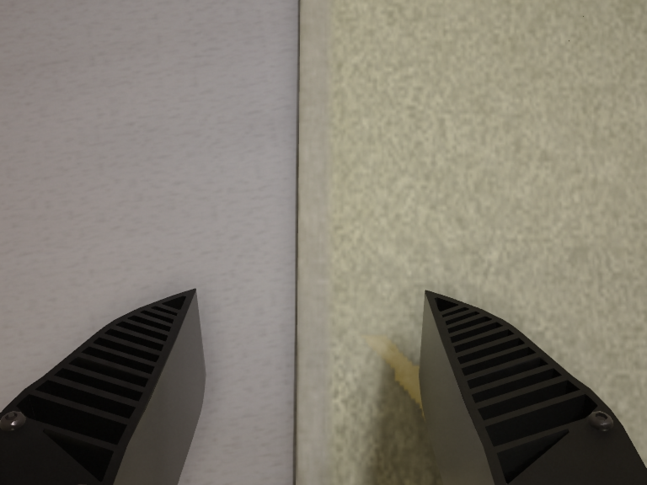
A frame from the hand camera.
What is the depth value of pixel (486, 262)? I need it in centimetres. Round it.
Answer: Pixel (486, 262) sits about 17 centimetres away.
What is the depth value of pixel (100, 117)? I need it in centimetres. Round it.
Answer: Pixel (100, 117) sits about 18 centimetres away.
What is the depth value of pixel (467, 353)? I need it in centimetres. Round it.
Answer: Pixel (467, 353) sits about 12 centimetres away.
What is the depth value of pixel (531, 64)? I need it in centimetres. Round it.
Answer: Pixel (531, 64) sits about 17 centimetres away.
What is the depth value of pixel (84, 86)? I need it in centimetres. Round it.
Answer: Pixel (84, 86) sits about 18 centimetres away.
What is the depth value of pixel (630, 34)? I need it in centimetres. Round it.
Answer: Pixel (630, 34) sits about 17 centimetres away.
